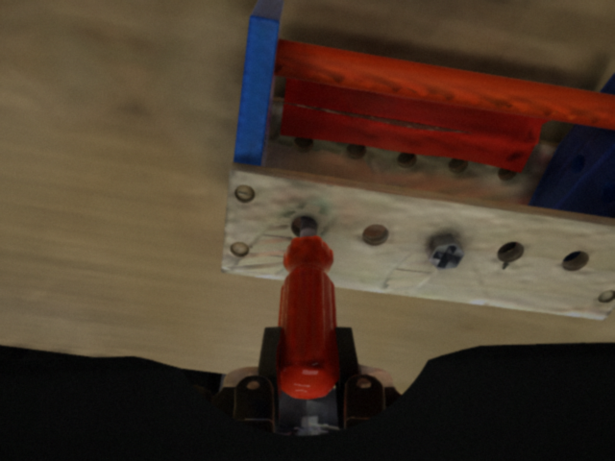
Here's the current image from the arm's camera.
(1) Need to know the nearer one: the grey toy bolt at (x=439, y=248) or the spot at (x=135, y=305).
Solution: The grey toy bolt at (x=439, y=248).
(2) distance from camera to the spot at (x=473, y=180)? No need to be exact. Write numbers in words.
Solution: Thirty-seven centimetres.
(3) What's the camera depth reading for the spot at (x=214, y=293)? No need to be exact. Write numbers in words.
Solution: Forty-five centimetres.
(4) What's the spatial distance between the grey toy bolt at (x=439, y=248) and the spot at (x=405, y=190)? No need to be exact. Write numbers in words.
Solution: Four centimetres.
(5) whats closer to the camera the spot at (x=405, y=190) or the spot at (x=290, y=13)
Solution: The spot at (x=405, y=190).
(6) please estimate depth for the spot at (x=307, y=7)
No need to be exact. Write numbers in words.
Solution: Thirty centimetres.
(7) In this picture, how far from the camera is the spot at (x=103, y=95)? No need to be exact. Write numbers in words.
Solution: Thirty-four centimetres.
